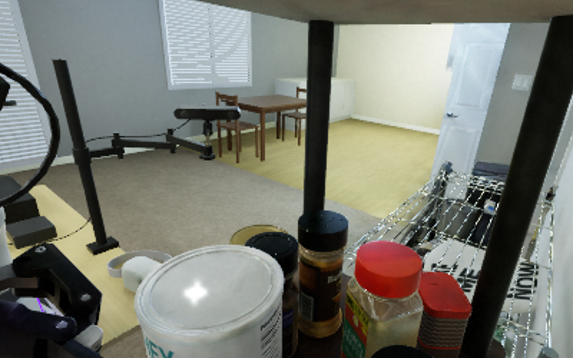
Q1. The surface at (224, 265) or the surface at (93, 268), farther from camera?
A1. surface at (93, 268)

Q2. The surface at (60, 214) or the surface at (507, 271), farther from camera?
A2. surface at (60, 214)

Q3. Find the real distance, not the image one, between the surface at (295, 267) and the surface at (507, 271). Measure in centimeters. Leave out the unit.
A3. 20.5

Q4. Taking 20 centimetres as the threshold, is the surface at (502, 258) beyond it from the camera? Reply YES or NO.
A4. YES.

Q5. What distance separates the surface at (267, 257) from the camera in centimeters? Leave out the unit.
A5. 27.4

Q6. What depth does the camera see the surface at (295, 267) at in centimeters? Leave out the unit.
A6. 30.5

